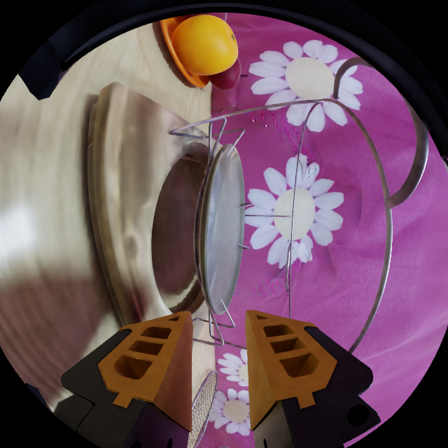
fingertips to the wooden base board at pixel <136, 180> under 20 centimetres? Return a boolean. true
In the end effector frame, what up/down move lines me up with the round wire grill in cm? 28.2 down
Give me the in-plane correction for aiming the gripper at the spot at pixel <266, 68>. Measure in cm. 7.4 right, then 25.2 up
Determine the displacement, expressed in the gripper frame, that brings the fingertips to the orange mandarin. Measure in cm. 1.1 left, then 19.7 up, then 6.8 forward
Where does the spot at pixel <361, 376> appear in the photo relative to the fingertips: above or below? below
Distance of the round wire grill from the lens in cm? 21.9
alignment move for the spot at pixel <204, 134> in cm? 1.5 left, then 11.4 up
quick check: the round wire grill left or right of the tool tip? left
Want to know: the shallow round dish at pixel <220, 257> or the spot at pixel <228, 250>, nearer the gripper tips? shallow round dish
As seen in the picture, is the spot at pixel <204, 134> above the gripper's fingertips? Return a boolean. true
